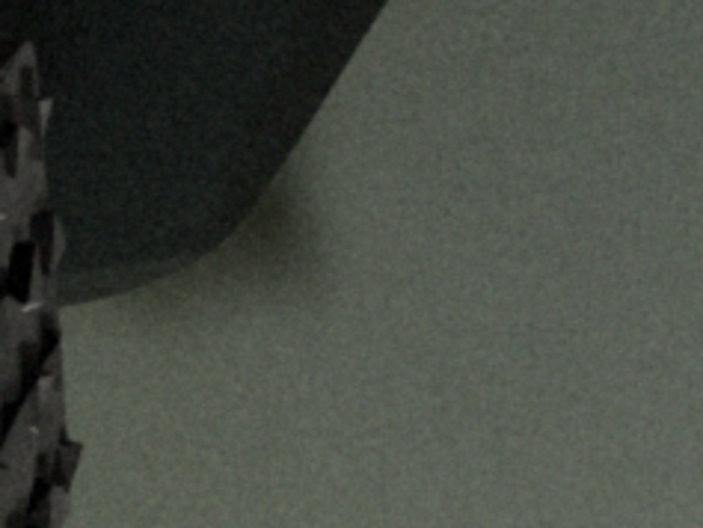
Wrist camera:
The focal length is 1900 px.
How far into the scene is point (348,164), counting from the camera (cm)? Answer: Roughly 103.9 cm.
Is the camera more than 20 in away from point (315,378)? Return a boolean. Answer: True
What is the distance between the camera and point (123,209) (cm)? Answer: It's about 82.9 cm away.
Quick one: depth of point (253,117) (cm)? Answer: Roughly 89.7 cm from the viewpoint.
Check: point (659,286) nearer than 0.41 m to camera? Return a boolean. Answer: False
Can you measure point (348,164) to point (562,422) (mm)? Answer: Just about 182 mm.
